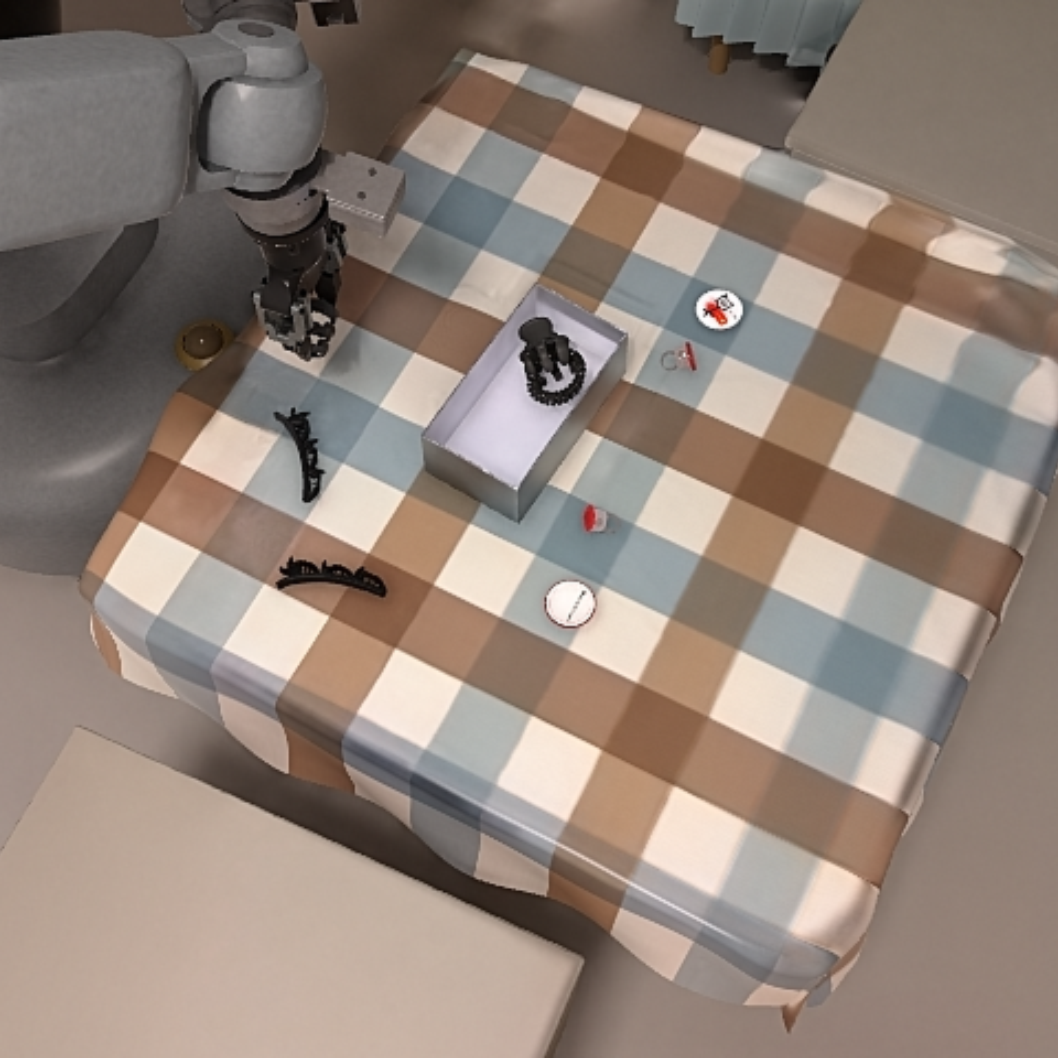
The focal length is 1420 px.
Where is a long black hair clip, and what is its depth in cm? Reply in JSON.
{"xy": [296, 576], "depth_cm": 120.0}
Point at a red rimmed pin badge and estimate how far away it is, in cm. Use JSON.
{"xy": [571, 600], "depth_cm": 120.4}
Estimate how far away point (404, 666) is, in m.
1.180
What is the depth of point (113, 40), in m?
0.809
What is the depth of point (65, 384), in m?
1.478
